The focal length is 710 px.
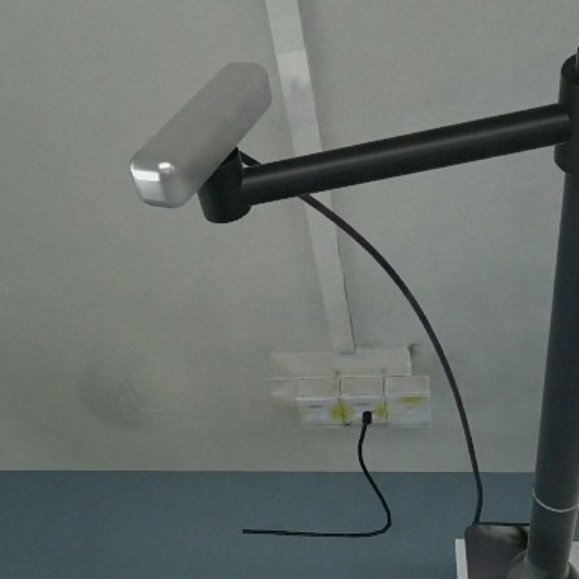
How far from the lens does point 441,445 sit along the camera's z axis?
4.926 feet

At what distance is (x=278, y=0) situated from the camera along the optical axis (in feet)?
2.902

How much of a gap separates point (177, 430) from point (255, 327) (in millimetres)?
395

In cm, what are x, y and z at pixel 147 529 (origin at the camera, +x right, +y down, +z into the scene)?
(-32.0, 54.0, 157.3)

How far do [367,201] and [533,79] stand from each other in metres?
0.283

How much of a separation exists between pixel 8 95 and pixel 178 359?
598mm

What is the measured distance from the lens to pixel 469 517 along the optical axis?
147.7cm

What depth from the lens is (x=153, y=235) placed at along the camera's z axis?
118.9cm

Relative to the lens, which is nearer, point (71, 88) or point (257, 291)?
point (71, 88)

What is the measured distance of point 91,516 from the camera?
1623 millimetres

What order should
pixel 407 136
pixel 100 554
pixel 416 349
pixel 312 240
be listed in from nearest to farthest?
pixel 407 136, pixel 312 240, pixel 416 349, pixel 100 554

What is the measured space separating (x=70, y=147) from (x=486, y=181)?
0.628 metres

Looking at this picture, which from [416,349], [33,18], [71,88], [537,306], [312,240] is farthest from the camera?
[416,349]

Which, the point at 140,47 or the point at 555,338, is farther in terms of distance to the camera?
the point at 140,47

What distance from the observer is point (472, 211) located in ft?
3.602

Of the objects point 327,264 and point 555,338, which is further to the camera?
point 327,264

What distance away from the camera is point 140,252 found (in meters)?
1.217

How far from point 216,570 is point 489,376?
0.686 metres

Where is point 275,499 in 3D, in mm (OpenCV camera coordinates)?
(-33, 467, 1578)

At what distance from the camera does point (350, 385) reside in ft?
4.169

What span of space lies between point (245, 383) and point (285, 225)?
1.364 feet

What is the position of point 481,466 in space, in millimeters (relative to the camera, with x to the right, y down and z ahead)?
(404, 375, 1536)

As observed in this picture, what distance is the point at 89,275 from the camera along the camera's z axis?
126.6 centimetres
